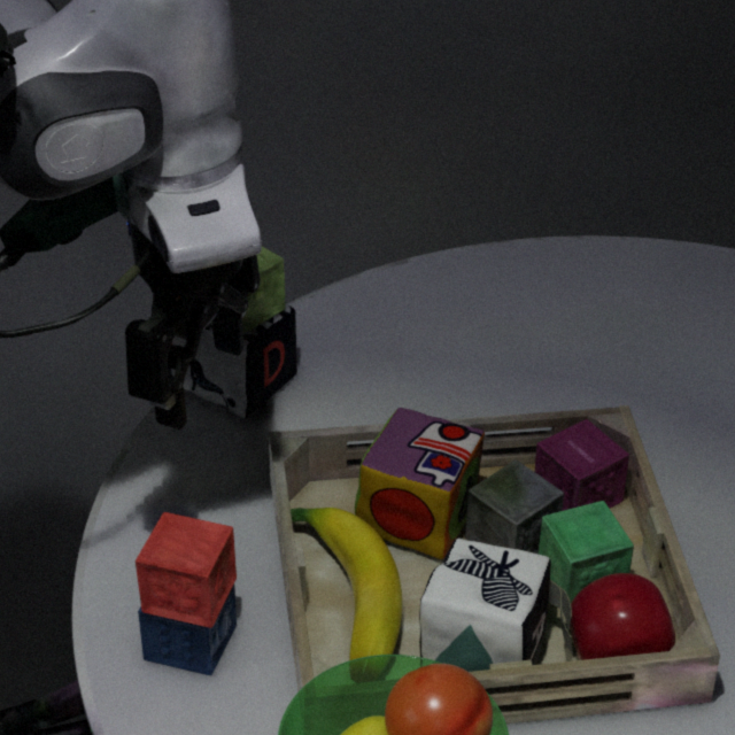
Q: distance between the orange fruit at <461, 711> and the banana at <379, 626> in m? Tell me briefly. About 0.16 m, straight-line.
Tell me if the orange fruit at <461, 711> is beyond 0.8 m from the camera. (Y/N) Y
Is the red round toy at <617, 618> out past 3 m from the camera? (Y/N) N
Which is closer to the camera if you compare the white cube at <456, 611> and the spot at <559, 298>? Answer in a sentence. The white cube at <456, 611> sits closer.
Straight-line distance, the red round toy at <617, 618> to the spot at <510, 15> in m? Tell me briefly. Approximately 0.89 m.
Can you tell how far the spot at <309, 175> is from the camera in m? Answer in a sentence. It's 2.06 m away.
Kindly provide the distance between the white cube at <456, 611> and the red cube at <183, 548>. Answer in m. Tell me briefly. Best guess: 0.20 m.
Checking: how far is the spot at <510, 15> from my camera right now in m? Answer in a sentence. It's 1.98 m away.
